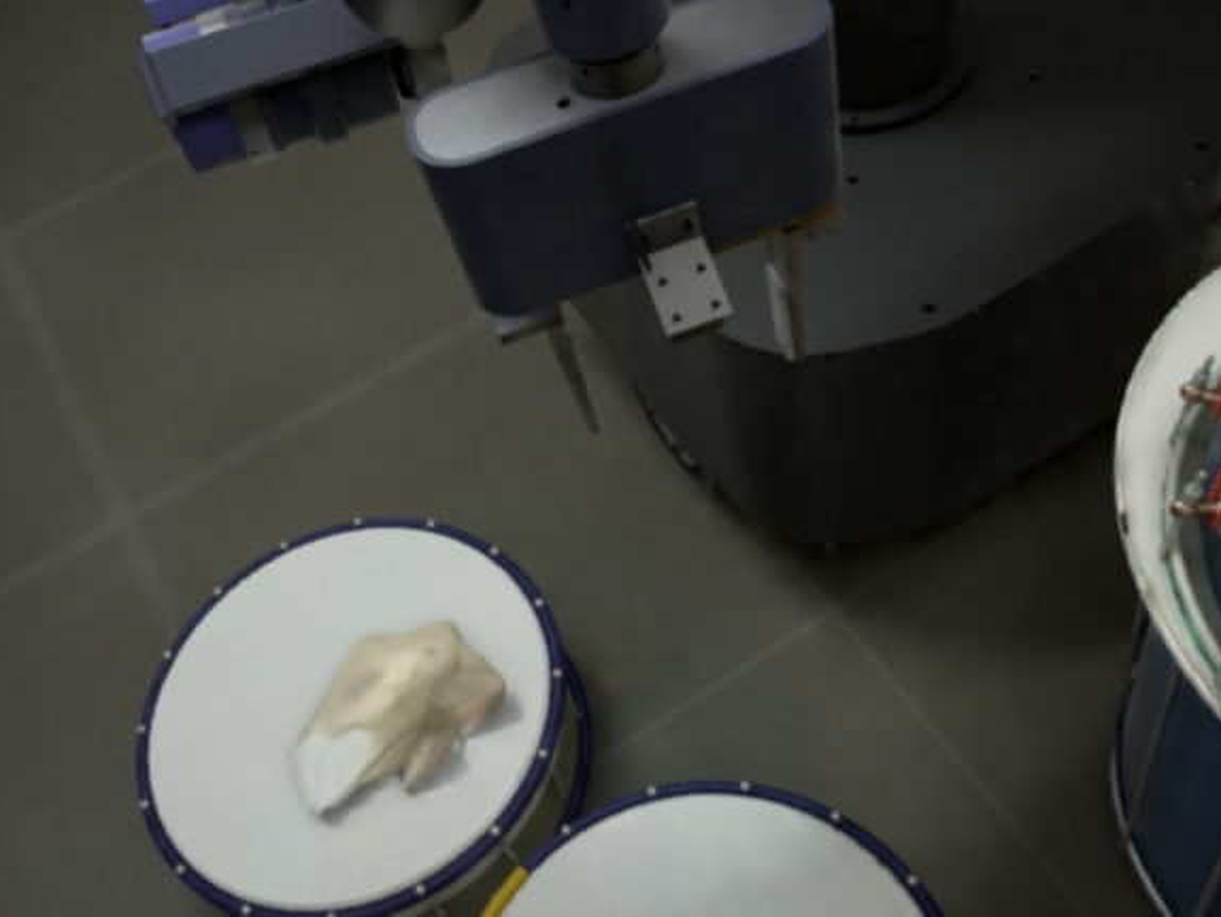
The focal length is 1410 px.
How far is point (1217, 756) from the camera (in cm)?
96.7
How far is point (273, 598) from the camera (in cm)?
138.0
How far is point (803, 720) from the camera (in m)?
1.37
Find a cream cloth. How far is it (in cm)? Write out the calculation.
Position in the image: (373, 709)
Edge pixels: (302, 794), (463, 642)
Apparent size = sqrt((463 - 302)^2 + (794 - 642)^2) = 221 px
Physical size ≈ 19.3 cm
Depth = focal length * physical size / apparent size = 1410 * 19.3 / 221 = 123.1 cm
